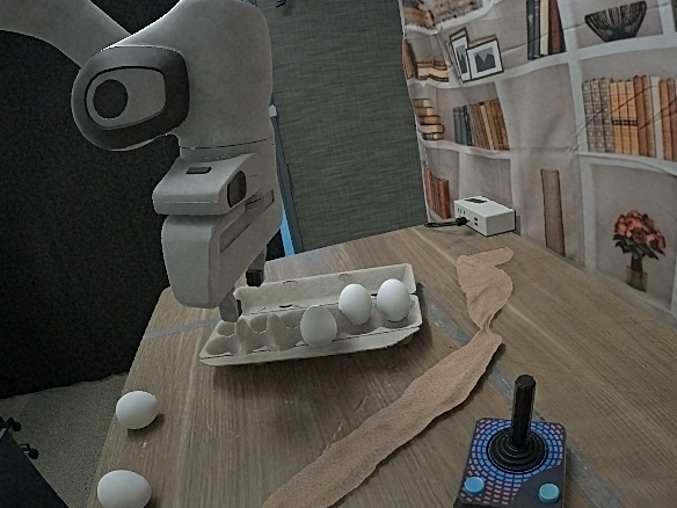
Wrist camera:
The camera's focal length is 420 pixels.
From the camera, the white egg @ (313, 321) is more distant than the tan adhesive wrap @ (330, 467) by 14 cm.
Measured from the camera, the farther of the point at (665, 501) and the point at (547, 267) is the point at (547, 267).
Of the point at (62, 492) and the white box @ (492, 224), the camera is farther from the point at (62, 492).
Depth-wise, the point at (216, 450) exceeds the point at (291, 479) by 5 cm.
The z-distance from the camera to the black joystick @ (506, 471) is 27 cm.
Looking through the camera, the point at (170, 152) is about 177 cm away.
The estimated depth of the point at (193, 111) from the camera is 31 cm.
